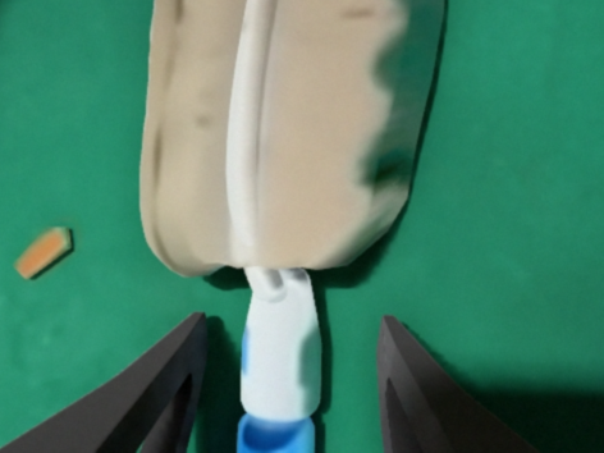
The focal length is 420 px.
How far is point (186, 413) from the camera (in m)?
0.097
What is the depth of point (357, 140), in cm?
9.1
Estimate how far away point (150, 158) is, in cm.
9.7
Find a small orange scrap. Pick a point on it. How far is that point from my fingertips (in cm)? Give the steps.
Where the fingertips would meet: pixel (292, 332), depth ≈ 11.2 cm
Small orange scrap: pixel (53, 241), depth ≈ 11.4 cm
Ahead = object depth − fingertip depth = 11.4 − 11.2 = 0.2 cm
Right of the fingertips ≈ -6.5 cm
Down from the fingertips ≈ -2.4 cm
Straight-line distance = √(ahead² + right² + down²) = √(0.2² + (-6.5)² + (-2.4)²) = 6.9 cm
